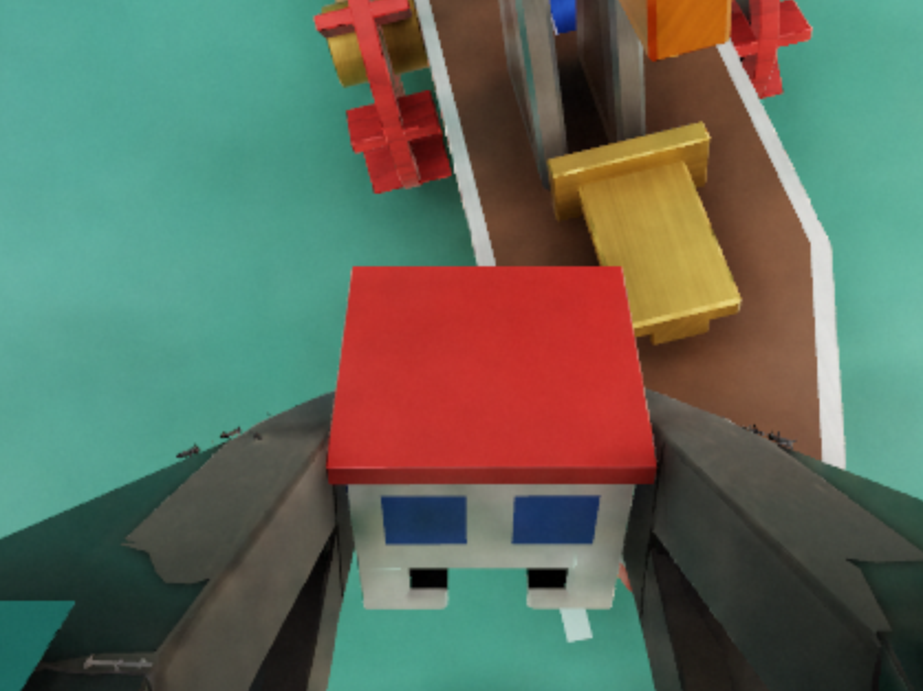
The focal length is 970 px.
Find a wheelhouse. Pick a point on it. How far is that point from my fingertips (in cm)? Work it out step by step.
Where the fingertips would meet: at (487, 401), depth: about 12.7 cm
Wheelhouse: at (472, 412), depth: about 10.1 cm
Ahead = object depth - fingertip depth = 10.1 - 12.7 = -2.6 cm
Right of the fingertips: about -0.2 cm
Down from the fingertips: about -0.1 cm
Straight-line distance = sqrt(ahead^2 + right^2 + down^2) = sqrt((-2.6)^2 + (-0.2)^2 + (-0.1)^2) = 2.6 cm
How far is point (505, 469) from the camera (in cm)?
9.6
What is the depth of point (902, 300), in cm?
20.7
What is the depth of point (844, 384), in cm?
19.9
